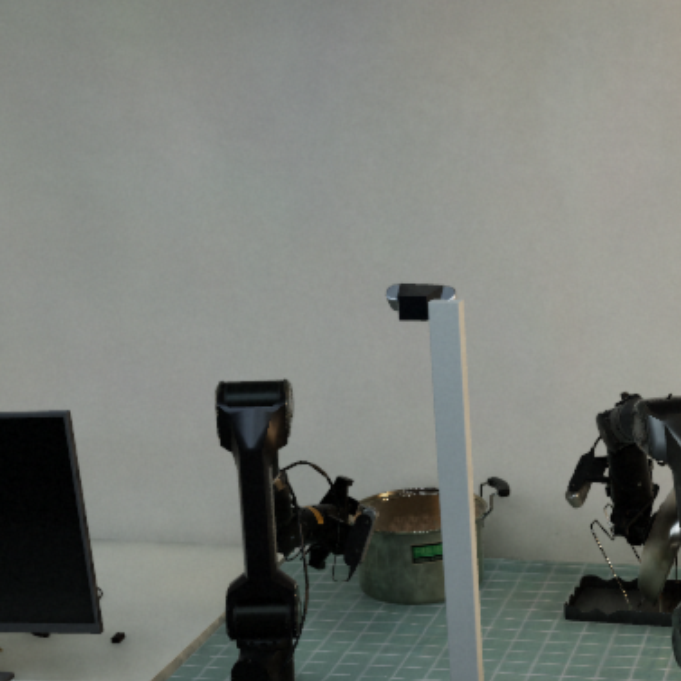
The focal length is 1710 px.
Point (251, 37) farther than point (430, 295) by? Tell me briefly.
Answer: About 73 cm.
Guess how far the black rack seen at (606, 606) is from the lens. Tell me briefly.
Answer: Its depth is about 259 cm.
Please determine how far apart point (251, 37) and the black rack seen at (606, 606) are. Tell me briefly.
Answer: Roughly 107 cm in a straight line.
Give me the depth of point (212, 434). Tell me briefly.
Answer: Approximately 299 cm.
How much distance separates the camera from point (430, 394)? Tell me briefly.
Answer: Estimated at 283 cm.
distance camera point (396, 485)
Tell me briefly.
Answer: Looks like 289 cm.
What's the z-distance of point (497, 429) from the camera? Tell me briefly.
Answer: About 280 cm.
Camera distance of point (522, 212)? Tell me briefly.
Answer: The depth is 270 cm.
